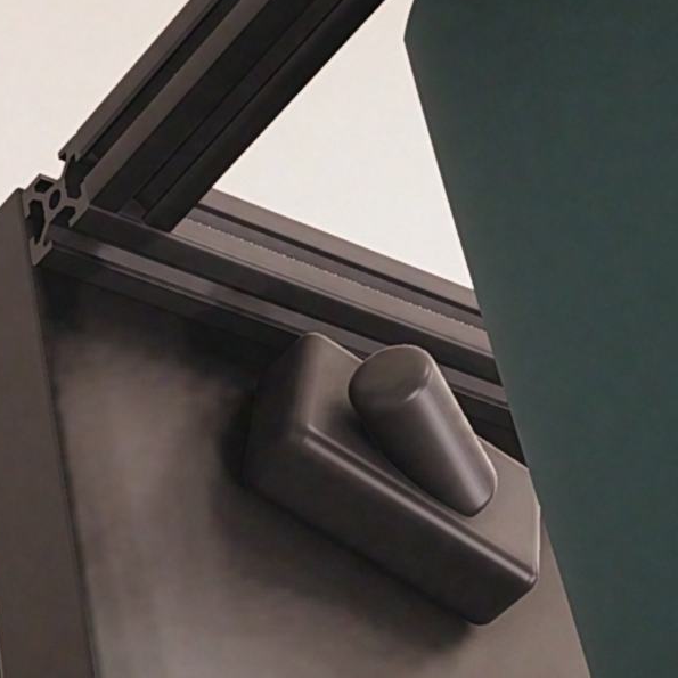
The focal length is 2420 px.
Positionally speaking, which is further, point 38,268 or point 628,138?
point 38,268

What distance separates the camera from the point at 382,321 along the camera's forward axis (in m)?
0.51

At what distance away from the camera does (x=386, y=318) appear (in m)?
0.51

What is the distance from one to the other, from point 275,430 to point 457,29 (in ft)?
0.28

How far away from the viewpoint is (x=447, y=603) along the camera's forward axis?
0.49 metres

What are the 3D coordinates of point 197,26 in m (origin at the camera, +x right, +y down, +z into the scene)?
(-0.026, -0.058, 0.450)

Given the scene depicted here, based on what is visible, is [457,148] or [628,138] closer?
[628,138]

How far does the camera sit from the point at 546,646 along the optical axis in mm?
507

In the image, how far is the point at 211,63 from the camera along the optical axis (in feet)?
1.45

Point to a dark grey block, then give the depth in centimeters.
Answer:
(394, 501), 47.1 centimeters

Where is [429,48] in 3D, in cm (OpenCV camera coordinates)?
(1.7, -5.4, 45.1)

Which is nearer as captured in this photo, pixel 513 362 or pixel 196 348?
pixel 513 362

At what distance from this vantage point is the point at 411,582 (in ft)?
1.59

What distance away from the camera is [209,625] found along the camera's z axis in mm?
443

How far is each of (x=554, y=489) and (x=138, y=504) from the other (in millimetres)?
89

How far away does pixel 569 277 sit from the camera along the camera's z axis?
0.40 meters

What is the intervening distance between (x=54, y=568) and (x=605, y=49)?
0.445 feet

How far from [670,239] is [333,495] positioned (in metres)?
0.12
